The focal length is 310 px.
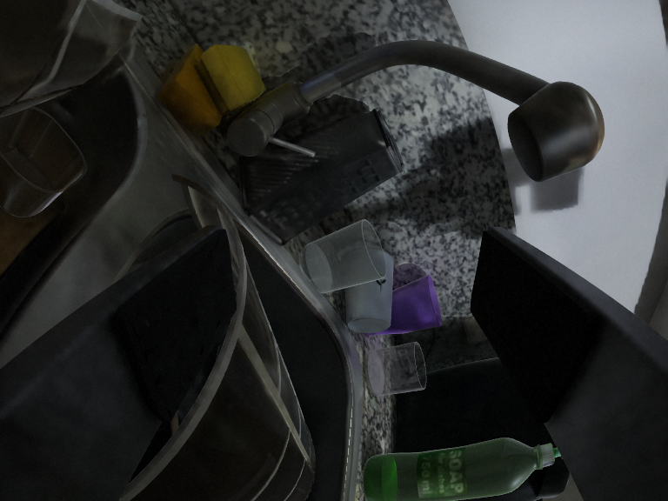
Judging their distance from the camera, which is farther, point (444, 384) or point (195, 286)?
point (444, 384)

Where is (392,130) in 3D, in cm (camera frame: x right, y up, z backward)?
(7.8, 16.0, -38.8)

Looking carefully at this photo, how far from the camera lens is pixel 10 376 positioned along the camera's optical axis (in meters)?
0.019

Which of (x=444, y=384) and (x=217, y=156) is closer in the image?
(x=217, y=156)

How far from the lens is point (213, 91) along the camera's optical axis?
0.918 ft

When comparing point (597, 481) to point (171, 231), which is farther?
point (171, 231)

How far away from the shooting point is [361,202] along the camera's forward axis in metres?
0.469

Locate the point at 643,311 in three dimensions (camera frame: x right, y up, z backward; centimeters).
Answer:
(93.6, -18.6, -59.6)

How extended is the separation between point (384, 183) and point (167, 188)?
0.986 feet

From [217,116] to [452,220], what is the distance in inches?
14.59

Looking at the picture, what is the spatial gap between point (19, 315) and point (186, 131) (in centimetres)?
23.1

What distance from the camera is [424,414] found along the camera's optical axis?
1.694 feet

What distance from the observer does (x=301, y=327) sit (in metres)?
0.437

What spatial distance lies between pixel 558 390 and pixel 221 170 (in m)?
0.336

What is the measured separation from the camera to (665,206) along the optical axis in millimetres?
385

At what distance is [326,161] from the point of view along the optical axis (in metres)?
0.311

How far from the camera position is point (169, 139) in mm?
257
